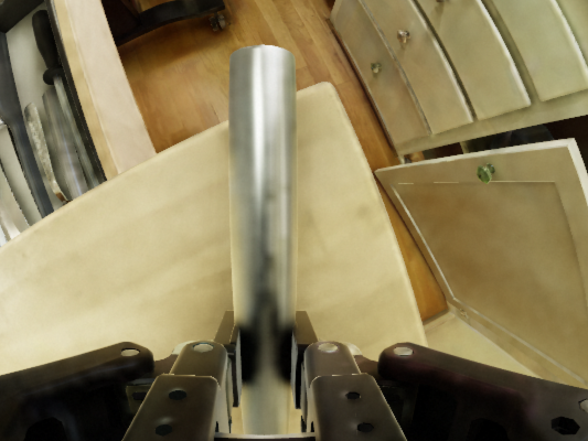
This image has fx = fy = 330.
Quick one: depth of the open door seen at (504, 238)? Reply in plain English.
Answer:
I'd say 20.8 inches.
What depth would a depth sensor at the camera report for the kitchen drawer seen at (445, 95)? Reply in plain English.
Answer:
Roughly 23.9 inches from the viewpoint.
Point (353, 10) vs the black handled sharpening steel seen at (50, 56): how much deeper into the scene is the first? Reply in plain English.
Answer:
By about 20.1 inches.
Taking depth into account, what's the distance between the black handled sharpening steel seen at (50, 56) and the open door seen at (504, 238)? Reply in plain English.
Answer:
That's roughly 29.6 inches.
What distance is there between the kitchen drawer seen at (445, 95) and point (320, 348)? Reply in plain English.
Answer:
Approximately 26.9 inches.
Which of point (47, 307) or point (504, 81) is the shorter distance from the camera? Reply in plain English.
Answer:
Point (47, 307) is closer to the camera.
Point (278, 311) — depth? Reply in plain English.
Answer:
Point (278, 311) sits about 3.7 inches away.
